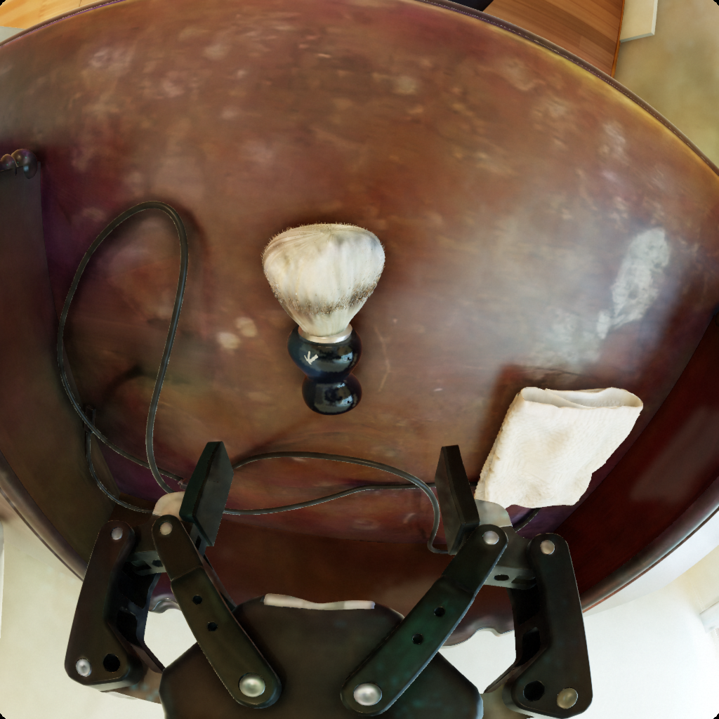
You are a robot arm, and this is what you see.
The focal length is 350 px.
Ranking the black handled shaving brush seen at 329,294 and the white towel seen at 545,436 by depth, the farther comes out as the white towel.
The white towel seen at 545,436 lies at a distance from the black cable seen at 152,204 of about 29.5 centimeters.
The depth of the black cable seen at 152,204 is 15.6 centimeters.
